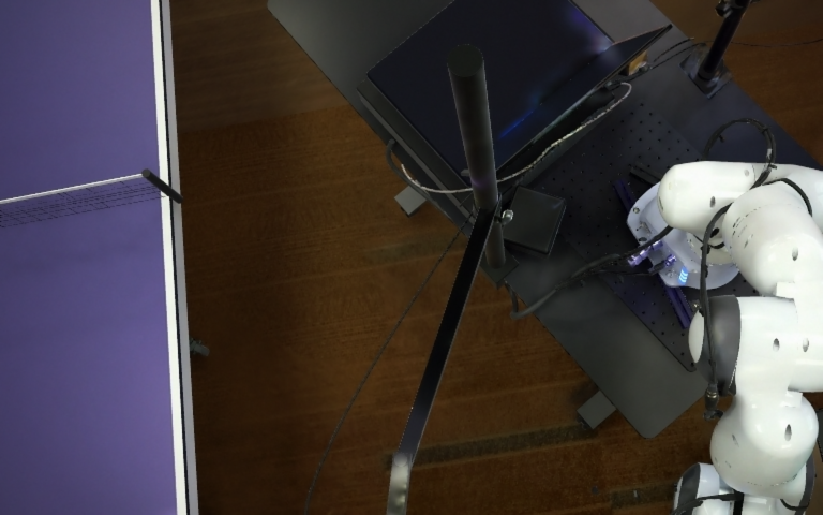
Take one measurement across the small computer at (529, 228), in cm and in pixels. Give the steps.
Physical span ≈ 11.9 cm
Edge pixels: (522, 252), (541, 192)
Apparent span = √((541 - 522)² + (252 - 192)²) = 63 px
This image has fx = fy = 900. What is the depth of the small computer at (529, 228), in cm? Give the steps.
Depth = focal length · physical span / apparent span = 900 · 11.9 / 63 = 170.0 cm
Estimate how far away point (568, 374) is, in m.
2.481
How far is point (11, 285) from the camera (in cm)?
192.3
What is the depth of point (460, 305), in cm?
129.0
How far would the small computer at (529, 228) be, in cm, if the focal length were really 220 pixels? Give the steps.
Depth = focal length · physical span / apparent span = 220 · 11.9 / 63 = 41.6 cm
